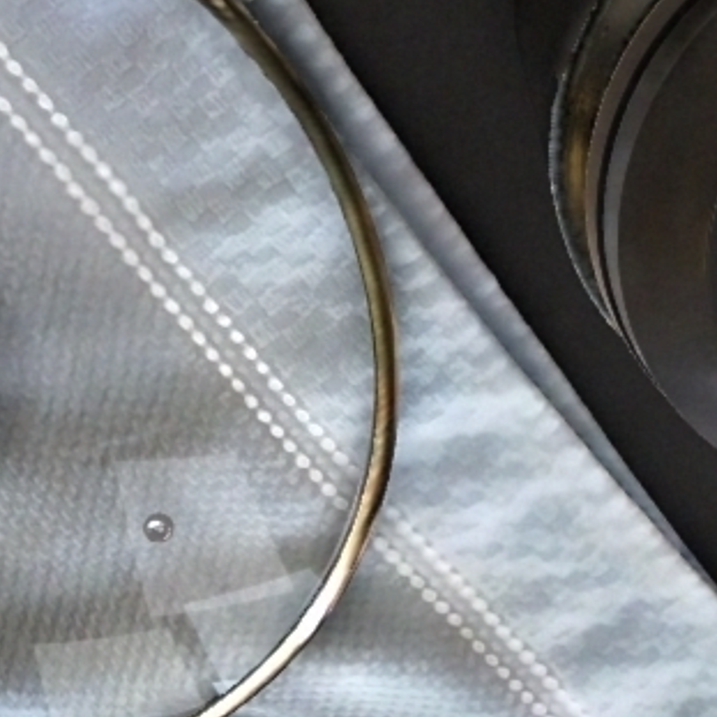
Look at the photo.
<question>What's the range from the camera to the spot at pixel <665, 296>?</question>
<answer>about 20.3 cm</answer>
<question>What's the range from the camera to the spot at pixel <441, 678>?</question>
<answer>about 48.6 cm</answer>
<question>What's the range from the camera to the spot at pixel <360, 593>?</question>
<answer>about 48.3 cm</answer>
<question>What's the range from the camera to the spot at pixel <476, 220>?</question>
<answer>about 45.5 cm</answer>
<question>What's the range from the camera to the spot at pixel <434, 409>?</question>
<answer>about 46.1 cm</answer>
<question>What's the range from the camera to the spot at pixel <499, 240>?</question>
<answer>about 45.6 cm</answer>
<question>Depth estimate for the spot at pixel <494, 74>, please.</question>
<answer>about 44.2 cm</answer>
